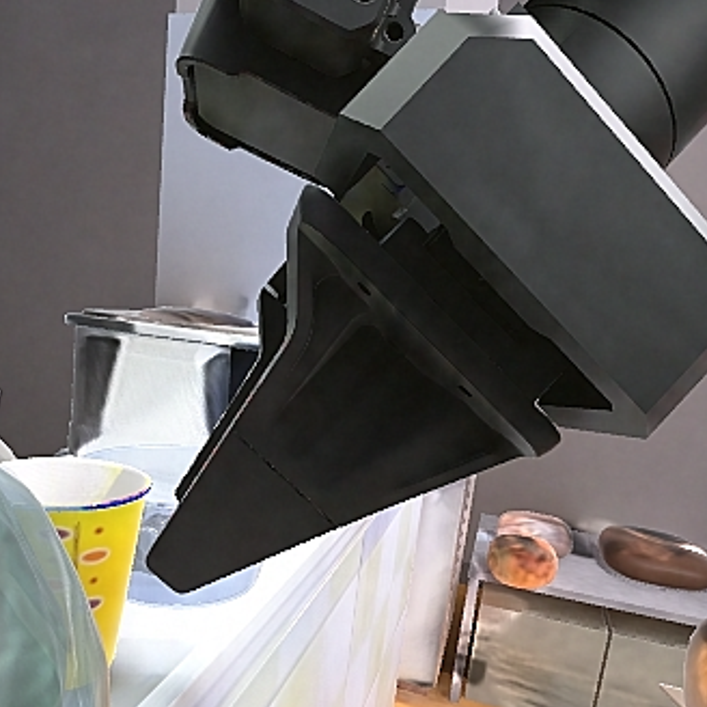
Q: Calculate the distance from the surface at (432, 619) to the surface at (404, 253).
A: roughly 205.8 cm
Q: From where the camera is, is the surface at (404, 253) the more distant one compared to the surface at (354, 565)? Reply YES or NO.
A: NO
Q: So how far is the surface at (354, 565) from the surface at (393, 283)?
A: roughly 71.7 cm
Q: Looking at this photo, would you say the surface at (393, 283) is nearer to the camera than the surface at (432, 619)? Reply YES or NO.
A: YES
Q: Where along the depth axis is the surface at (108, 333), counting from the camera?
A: roughly 65.3 cm
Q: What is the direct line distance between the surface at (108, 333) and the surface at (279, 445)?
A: roughly 58.0 cm
